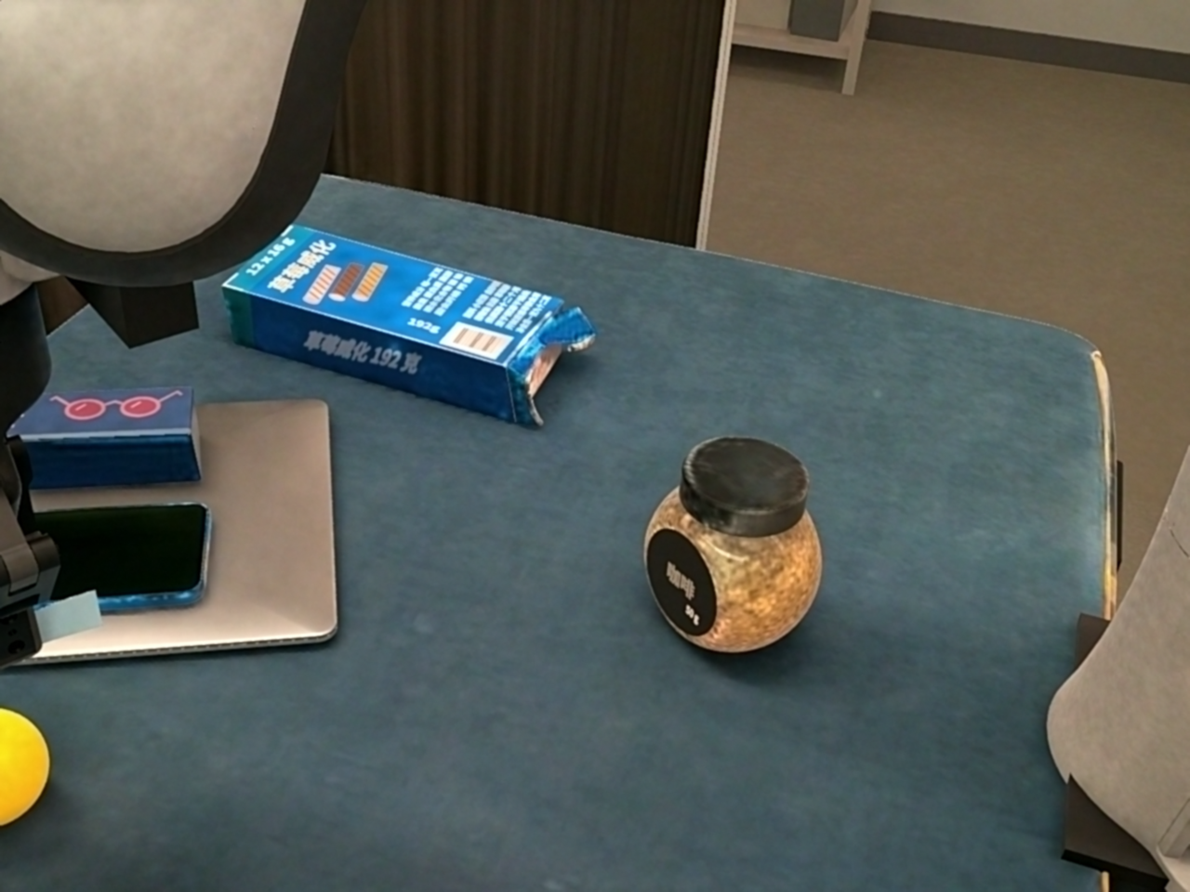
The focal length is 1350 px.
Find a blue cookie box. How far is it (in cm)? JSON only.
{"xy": [324, 285], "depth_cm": 90.9}
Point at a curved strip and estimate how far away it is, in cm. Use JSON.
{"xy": [59, 616], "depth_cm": 54.6}
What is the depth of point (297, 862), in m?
0.58
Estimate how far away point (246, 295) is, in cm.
89.5
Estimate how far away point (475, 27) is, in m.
1.42
